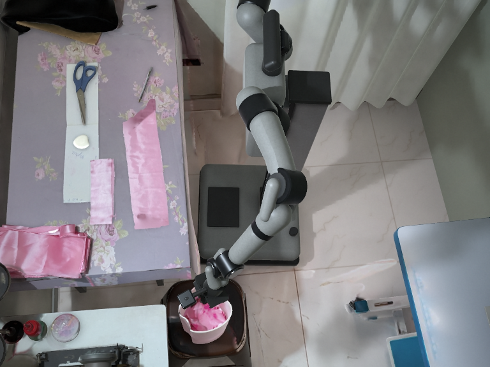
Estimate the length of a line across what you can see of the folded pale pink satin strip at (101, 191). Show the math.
Real size ≈ 7.1 cm
Edge pixels: (90, 191), (113, 191)
Size in pixels = 113 - 90 = 23 px
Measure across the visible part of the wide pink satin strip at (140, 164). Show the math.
Real size ≈ 11.1 cm
Edge pixels: (127, 166), (161, 162)
Size in pixels = sqrt((161 - 127)^2 + (166 - 162)^2) = 34 px
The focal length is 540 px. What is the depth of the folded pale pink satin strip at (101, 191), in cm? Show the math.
Distance from the camera = focal length * real size / size in pixels = 540 * 7.1 / 23 = 166.7 cm
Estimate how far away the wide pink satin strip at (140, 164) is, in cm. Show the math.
Distance from the camera = focal length * real size / size in pixels = 540 * 11.1 / 34 = 176.3 cm
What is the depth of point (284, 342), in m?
2.496
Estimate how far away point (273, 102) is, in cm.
147.3
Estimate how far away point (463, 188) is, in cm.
263.6
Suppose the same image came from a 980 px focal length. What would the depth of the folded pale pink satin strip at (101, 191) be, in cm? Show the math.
Distance from the camera = focal length * real size / size in pixels = 980 * 7.1 / 23 = 302.5 cm
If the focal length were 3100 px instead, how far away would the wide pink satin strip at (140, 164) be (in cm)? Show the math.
Distance from the camera = focal length * real size / size in pixels = 3100 * 11.1 / 34 = 1012.1 cm
